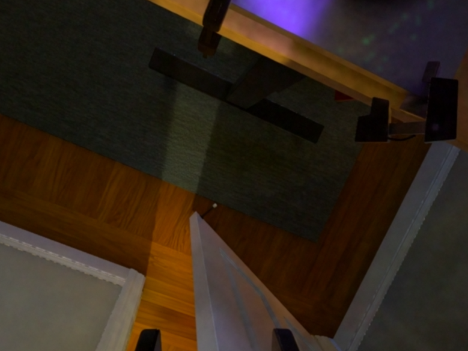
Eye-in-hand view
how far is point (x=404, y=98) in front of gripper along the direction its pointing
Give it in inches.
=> 9.9
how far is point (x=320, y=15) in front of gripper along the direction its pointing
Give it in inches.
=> 9.0
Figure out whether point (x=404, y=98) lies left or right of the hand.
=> right
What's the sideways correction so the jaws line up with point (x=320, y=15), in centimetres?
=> right: 11.6
